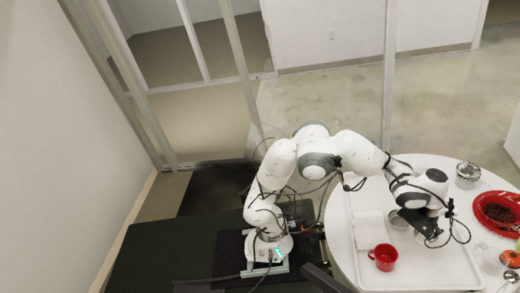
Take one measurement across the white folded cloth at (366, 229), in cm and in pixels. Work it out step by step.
True span ≈ 14.7 cm
Endpoints: (354, 232), (385, 225)
Span in pixels = √((385 − 354)² + (232 − 225)²) = 32 px
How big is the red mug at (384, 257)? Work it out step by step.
True span ≈ 10.6 cm
Endpoints: (375, 265), (396, 249)
Span in pixels = √((396 − 375)² + (265 − 249)²) = 26 px
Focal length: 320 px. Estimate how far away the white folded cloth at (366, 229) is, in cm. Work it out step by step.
Distance from the camera = focal length × true span ÷ span in pixels = 320 × 14.7 ÷ 32 = 147.0 cm
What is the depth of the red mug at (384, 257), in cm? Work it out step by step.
Distance from the camera = focal length × true span ÷ span in pixels = 320 × 10.6 ÷ 26 = 130.5 cm
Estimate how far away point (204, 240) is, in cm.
159.8
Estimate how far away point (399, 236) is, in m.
1.399
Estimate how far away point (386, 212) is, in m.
1.507
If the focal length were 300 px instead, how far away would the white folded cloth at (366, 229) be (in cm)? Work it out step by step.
Distance from the camera = focal length × true span ÷ span in pixels = 300 × 14.7 ÷ 32 = 137.8 cm
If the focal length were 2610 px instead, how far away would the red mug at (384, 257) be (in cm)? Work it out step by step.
Distance from the camera = focal length × true span ÷ span in pixels = 2610 × 10.6 ÷ 26 = 1064.1 cm
